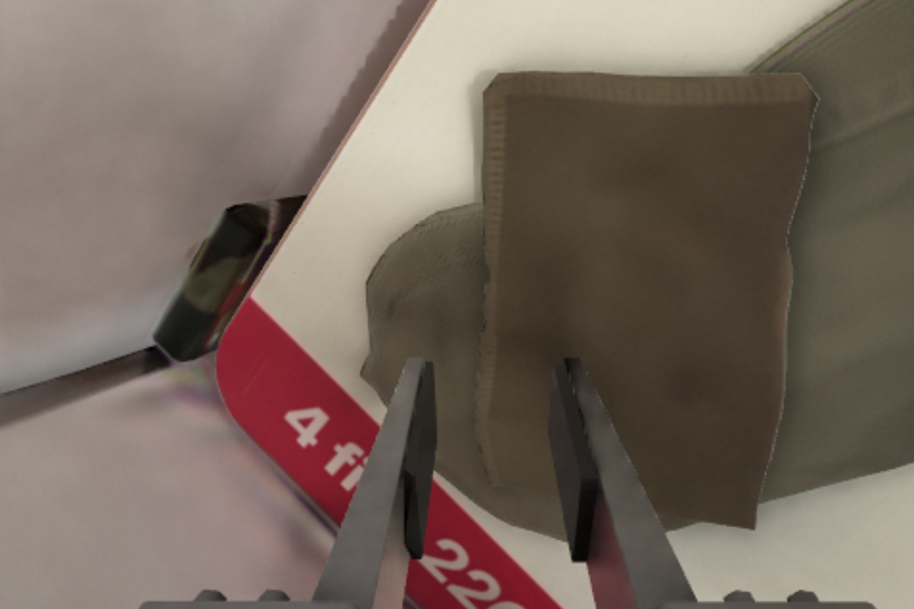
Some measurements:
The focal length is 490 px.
distance camera to the spot at pixel (x=890, y=56) - 0.121 m.
gripper tip distance to the spot at pixel (x=110, y=500) - 0.169 m.
vertical aim offset for the spot at pixel (x=449, y=468), gripper frame - Down 0.071 m.
fingertips to the spot at pixel (x=449, y=468) along approach axis - 0.051 m.
L/R offset from the fingertips to the spot at pixel (x=890, y=56) - Right 0.097 m.
wrist cam up-down from the gripper axis to the spot at pixel (x=890, y=56) - Up 0.081 m.
